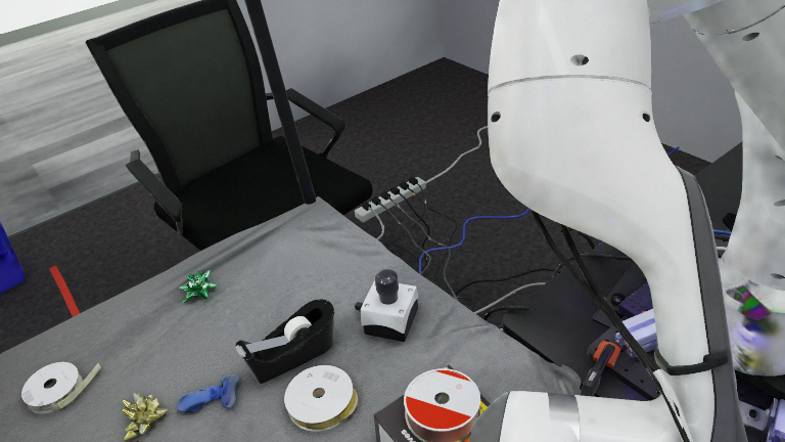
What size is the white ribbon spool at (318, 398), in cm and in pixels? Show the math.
Real size ≈ 9.9 cm
Opposite edges: (288, 413), (352, 383)
Size in pixels = √((352 - 288)² + (413 - 383)²) = 71 px
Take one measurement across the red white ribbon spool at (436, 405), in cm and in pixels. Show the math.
Real size ≈ 9.4 cm
Opposite edges: (404, 405), (479, 405)
Size in pixels = 479 - 404 = 75 px
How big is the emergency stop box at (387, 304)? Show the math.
Real size ≈ 8.8 cm
Opposite edges: (366, 296), (414, 316)
Size in pixels = √((414 - 366)² + (316 - 296)²) = 52 px
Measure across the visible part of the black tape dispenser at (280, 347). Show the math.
Real size ≈ 14.5 cm
Opposite edges: (247, 366), (334, 317)
Size in pixels = √((334 - 247)² + (366 - 317)²) = 100 px
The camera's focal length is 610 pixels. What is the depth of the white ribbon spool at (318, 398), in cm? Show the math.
Distance from the camera = focal length · real size / size in pixels = 610 · 9.9 / 71 = 85.1 cm
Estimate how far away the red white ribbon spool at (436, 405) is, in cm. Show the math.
Distance from the camera = focal length · real size / size in pixels = 610 · 9.4 / 75 = 76.5 cm
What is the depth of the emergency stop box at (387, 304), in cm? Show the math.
Distance from the camera = focal length · real size / size in pixels = 610 · 8.8 / 52 = 103.2 cm
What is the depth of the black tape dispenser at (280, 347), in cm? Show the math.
Distance from the camera = focal length · real size / size in pixels = 610 · 14.5 / 100 = 88.5 cm
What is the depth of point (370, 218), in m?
2.418
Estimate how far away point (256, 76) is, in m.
1.901
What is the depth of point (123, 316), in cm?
108.4
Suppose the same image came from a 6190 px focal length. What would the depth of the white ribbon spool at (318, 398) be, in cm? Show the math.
Distance from the camera = focal length · real size / size in pixels = 6190 · 9.9 / 71 = 863.1 cm
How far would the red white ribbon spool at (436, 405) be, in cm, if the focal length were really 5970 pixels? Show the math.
Distance from the camera = focal length · real size / size in pixels = 5970 · 9.4 / 75 = 748.2 cm
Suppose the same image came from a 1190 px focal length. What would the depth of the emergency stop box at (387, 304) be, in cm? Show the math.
Distance from the camera = focal length · real size / size in pixels = 1190 · 8.8 / 52 = 201.4 cm
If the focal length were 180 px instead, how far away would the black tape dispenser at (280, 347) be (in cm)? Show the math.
Distance from the camera = focal length · real size / size in pixels = 180 · 14.5 / 100 = 26.1 cm
